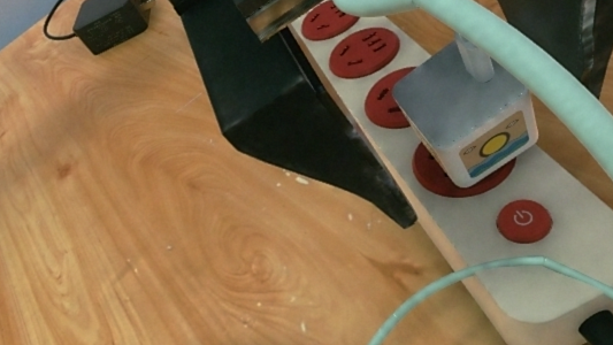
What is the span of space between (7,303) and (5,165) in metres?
0.157

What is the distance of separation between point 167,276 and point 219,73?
16.1 cm

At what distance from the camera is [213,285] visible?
23.2 centimetres

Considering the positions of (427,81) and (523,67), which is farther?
(427,81)

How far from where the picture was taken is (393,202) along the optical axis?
0.477 ft

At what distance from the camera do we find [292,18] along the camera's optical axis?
0.098 m

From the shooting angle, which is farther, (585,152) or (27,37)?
(27,37)

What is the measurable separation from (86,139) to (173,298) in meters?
0.188

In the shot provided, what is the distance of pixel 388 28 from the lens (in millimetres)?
259

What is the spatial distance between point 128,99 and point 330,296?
0.258m

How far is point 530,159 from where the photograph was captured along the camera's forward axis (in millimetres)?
176

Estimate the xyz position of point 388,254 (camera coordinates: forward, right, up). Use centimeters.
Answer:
(20.8, 3.4, -3.4)

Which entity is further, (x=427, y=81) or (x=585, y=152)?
(x=585, y=152)

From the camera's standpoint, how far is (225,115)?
0.106 meters

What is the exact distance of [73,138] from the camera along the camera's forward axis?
37.9 cm

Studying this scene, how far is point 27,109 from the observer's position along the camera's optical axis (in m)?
0.448

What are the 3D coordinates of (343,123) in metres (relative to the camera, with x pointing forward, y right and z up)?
(0.114, 0.008, 0.011)
